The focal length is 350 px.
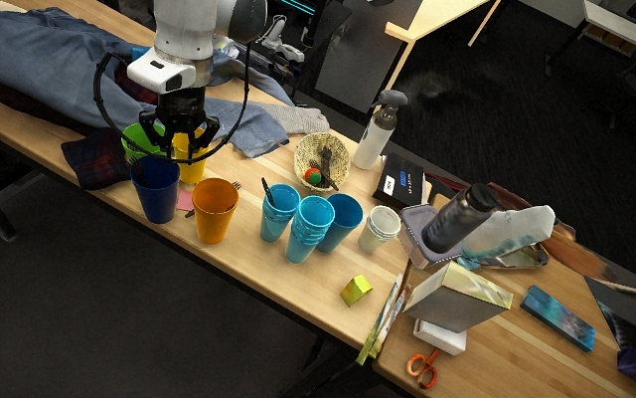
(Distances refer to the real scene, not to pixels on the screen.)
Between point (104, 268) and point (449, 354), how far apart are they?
1.543 meters

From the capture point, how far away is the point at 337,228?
0.767m

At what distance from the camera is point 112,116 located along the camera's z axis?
0.831 m

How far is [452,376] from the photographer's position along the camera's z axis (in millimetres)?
787

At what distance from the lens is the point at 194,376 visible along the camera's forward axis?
1489 mm

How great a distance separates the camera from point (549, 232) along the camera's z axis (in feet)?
2.489

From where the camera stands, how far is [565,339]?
935 mm

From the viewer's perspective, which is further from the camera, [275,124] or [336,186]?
[275,124]

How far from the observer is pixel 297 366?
1.622m

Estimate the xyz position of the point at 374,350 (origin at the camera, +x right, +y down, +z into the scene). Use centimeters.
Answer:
(12.1, 32.6, 76.4)

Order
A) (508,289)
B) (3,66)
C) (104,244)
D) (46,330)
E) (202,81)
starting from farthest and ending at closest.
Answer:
(104,244), (46,330), (508,289), (3,66), (202,81)

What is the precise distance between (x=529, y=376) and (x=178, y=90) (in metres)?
0.975

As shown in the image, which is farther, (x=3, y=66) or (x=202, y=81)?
(x=3, y=66)

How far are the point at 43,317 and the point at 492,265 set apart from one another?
1.725 m

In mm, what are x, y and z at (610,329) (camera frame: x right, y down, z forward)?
(825, 368, 1000)

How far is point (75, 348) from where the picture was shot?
1435mm

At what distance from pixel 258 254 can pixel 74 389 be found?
1.126m
